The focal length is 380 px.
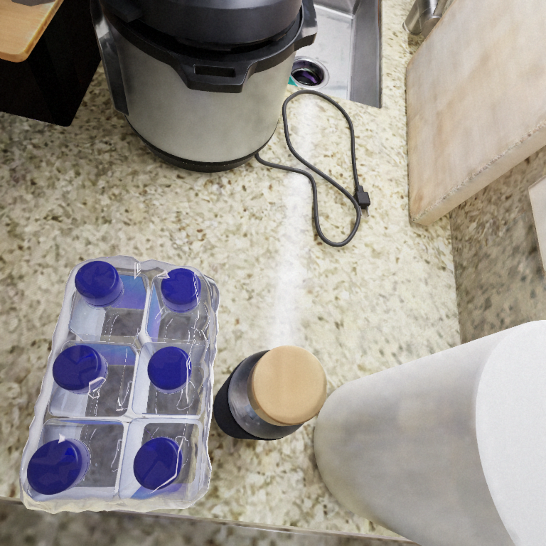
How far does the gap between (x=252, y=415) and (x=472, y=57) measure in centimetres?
59.2

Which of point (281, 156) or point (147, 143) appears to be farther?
point (281, 156)

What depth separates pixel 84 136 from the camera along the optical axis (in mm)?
544

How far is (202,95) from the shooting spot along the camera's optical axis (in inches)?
16.62

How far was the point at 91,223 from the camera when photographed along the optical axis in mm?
494

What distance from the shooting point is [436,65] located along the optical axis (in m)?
0.64

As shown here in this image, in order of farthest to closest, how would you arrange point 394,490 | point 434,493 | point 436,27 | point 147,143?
point 436,27
point 147,143
point 394,490
point 434,493

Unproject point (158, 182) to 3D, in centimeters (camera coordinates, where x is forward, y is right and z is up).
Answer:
(54.0, -16.5, 13.0)

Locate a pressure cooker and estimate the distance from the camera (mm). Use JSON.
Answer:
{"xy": [159, 75], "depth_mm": 408}

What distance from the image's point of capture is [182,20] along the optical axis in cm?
36.2

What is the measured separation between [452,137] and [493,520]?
0.51 meters

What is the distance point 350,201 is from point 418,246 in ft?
0.42

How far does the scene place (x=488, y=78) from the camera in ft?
1.65

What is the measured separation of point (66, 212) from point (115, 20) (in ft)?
0.77

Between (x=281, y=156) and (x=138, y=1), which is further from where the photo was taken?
(x=281, y=156)

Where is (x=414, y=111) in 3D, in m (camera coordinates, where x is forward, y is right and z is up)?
(0.674, 0.253, 0.290)

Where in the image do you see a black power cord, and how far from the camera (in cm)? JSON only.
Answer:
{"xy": [362, 202], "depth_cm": 58.0}

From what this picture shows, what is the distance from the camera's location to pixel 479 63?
531 mm

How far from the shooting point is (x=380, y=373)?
1.219 feet
